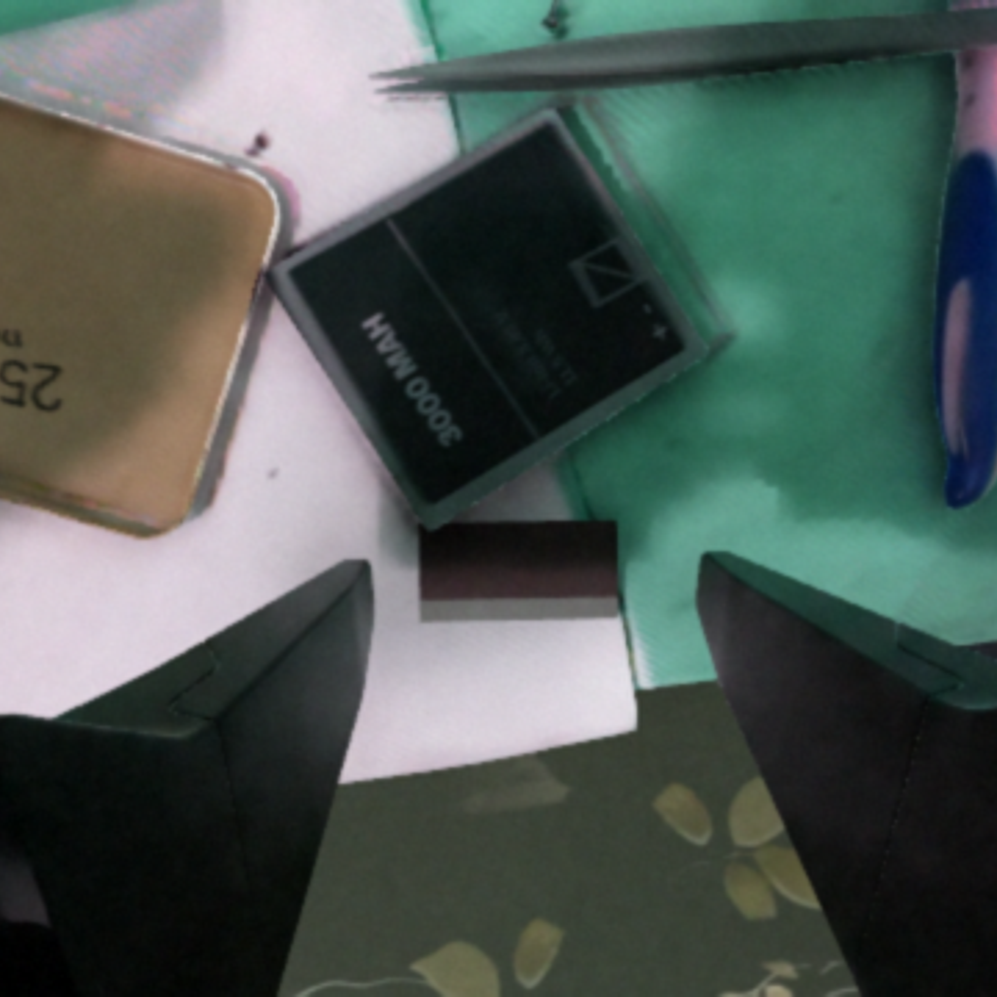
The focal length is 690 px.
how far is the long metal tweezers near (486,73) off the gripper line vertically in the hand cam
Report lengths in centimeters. Go 8.5 cm up.
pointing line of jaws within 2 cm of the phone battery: no
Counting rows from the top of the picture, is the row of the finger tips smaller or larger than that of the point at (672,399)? The row number is larger for the finger tips.
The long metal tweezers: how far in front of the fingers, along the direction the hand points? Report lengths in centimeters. Something like 6.7 cm.
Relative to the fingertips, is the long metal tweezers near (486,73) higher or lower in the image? In the image, the long metal tweezers near (486,73) appears higher than the fingertips.
